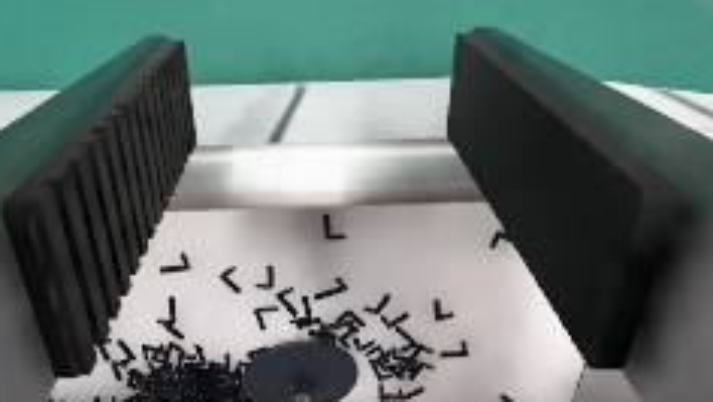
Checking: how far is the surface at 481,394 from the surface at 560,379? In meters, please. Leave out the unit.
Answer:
0.044
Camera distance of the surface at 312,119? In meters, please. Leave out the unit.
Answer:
0.162
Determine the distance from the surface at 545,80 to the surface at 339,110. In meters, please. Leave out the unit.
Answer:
0.104
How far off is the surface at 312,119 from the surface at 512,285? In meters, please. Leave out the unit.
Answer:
0.161
